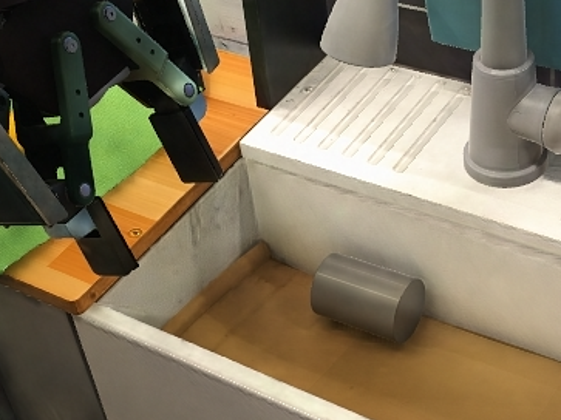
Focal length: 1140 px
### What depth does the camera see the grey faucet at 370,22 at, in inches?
21 inches.

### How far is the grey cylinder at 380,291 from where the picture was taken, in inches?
28 inches.

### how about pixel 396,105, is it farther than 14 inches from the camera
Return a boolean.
True

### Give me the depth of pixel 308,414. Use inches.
23 inches.

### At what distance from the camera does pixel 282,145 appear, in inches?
29 inches.

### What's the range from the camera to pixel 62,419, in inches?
30 inches.

